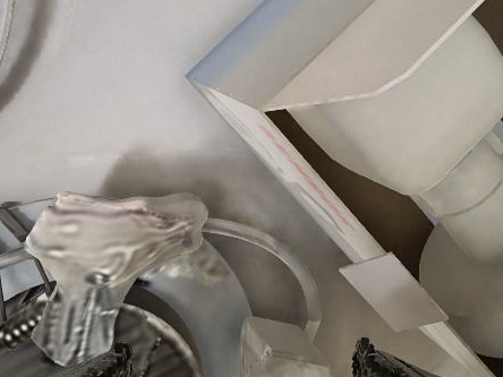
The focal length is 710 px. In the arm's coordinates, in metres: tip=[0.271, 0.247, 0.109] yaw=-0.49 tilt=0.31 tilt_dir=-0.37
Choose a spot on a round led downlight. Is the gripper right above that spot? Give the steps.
Round led downlight: pixel (218, 224)
Spot straight below the gripper: (182, 269)
Gap right in the picture: about 0.009 m
Gap up in the picture: about 0.019 m
Picture right, in the arm's axes = (cos(yaw), sin(yaw)) = (cos(-0.49), sin(-0.49)) = (0.882, -0.471)
Picture up, in the arm's axes = (-sin(yaw), cos(yaw)) = (0.471, 0.882)
Move = gap right * picture right + gap up * picture up = 0.009 * (0.882, -0.471) + 0.019 * (0.471, 0.882) = (0.017, 0.013) m
Target = tip + move = (0.271, 0.247) + (0.017, 0.013) = (0.288, 0.260) m
Length of the move = sqrt(0.017^2 + 0.013^2) = 0.021 m
Lined up (within 0.02 m)? 0.021 >= 0.02, so no
